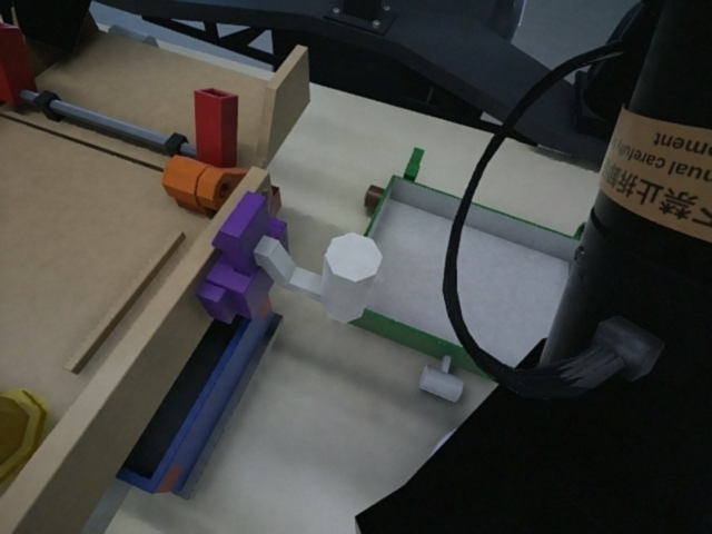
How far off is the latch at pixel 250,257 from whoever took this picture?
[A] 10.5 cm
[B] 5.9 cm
A

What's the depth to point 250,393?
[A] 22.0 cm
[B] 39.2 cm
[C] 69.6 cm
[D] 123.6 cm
A

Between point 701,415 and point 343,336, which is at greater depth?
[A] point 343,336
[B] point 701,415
A

